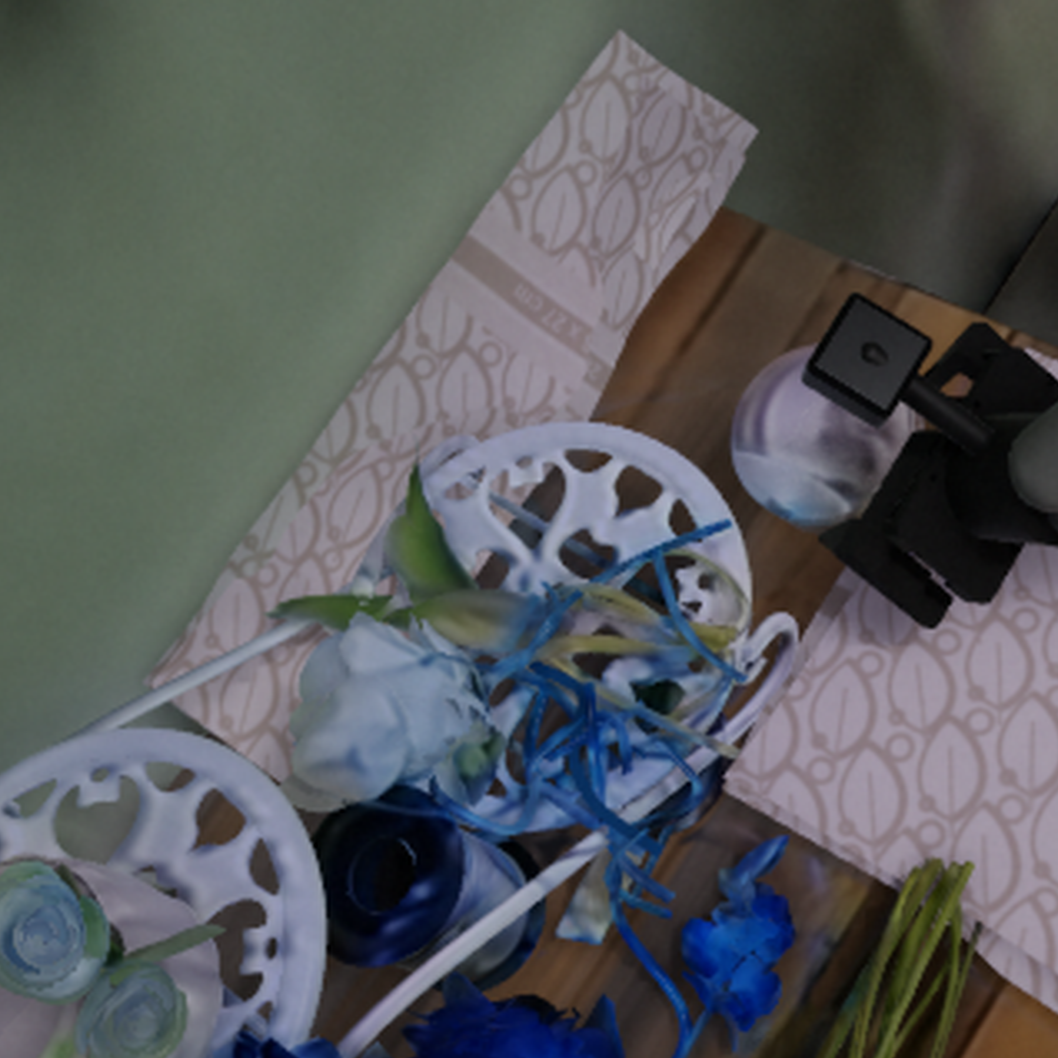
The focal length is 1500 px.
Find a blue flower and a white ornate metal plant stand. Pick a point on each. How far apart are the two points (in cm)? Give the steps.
Blue flower: at (703, 943), depth ≈ 72.5 cm
White ornate metal plant stand: at (217, 766), depth ≈ 64.5 cm
Difference in the image plane ≈ 22.6 cm
Depth difference = 72.5 - 64.5 = 8.0 cm
Distance = √(difference in the image plane² + depth difference²) = √(22.6² + 8.0²) = 24.0 cm
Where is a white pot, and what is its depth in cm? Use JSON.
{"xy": [61, 969], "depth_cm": 49.0}
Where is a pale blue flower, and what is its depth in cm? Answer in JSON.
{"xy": [351, 723], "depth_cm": 68.5}
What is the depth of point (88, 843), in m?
0.842
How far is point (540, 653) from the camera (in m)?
0.734
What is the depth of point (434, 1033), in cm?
61.7
